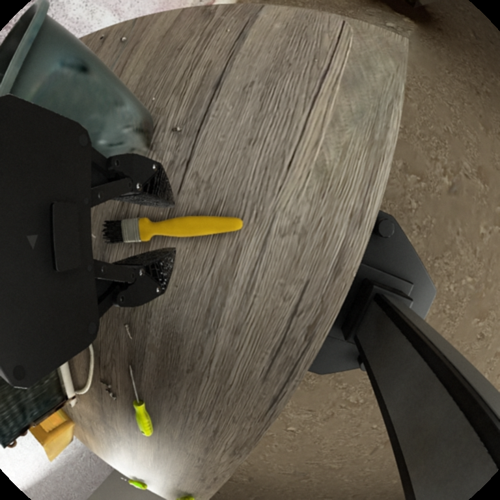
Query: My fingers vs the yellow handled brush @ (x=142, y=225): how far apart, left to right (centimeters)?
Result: 4.6 cm to the left.
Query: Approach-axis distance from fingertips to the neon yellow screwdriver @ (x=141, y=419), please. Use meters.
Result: 0.023 m.
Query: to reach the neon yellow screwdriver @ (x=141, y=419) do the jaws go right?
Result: No.
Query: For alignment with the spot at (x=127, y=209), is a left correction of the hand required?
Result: Yes.
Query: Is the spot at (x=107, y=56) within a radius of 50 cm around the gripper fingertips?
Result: Yes.
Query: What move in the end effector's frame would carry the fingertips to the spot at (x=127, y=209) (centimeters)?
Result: 7.8 cm to the left / 2.2 cm up / 3.9 cm forward.
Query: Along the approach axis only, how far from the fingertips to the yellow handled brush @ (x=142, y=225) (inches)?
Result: 0.9 in.
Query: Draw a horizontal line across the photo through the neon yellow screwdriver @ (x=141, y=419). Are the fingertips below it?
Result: No.
